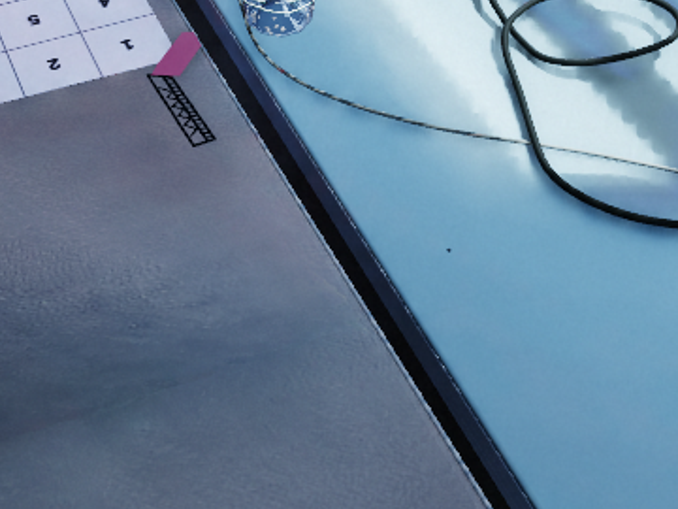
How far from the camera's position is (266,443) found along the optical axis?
58.0 centimetres

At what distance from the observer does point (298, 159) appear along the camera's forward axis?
31.70 inches

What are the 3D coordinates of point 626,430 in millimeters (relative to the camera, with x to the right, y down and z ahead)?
(174, 106, 650)

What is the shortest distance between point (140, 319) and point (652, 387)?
1.063 ft

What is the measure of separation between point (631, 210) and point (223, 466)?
0.370 metres

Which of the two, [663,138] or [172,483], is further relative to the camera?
[663,138]

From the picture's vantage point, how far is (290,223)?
0.681 m

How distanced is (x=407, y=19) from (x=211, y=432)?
45.1cm

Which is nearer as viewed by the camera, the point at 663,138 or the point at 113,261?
the point at 113,261

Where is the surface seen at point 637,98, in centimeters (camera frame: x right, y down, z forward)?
(24.1, -12.7, 84.2)

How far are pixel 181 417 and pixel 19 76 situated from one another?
1.044 ft

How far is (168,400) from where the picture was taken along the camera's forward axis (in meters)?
0.592

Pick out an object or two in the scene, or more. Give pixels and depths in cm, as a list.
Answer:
- white paper (27, 16): 79.6 cm

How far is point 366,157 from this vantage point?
0.780 metres

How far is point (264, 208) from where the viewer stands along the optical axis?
68.8cm

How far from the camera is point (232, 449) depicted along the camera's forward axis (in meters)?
0.576

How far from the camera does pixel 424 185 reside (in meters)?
0.765

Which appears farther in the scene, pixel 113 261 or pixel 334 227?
pixel 334 227
